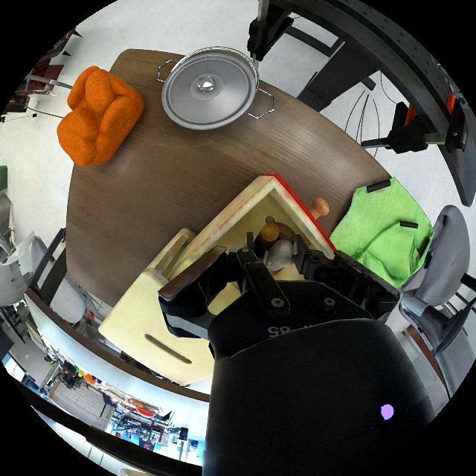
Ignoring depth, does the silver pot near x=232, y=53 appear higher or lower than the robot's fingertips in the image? higher
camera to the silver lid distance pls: around 13.8 cm
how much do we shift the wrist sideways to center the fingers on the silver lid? left by 6.1 cm
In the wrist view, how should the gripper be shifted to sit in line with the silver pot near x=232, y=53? left by 4.0 cm, up by 20.5 cm
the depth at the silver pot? around 12.7 cm
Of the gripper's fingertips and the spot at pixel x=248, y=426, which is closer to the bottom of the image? the spot at pixel x=248, y=426
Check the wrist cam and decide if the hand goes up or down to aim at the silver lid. up
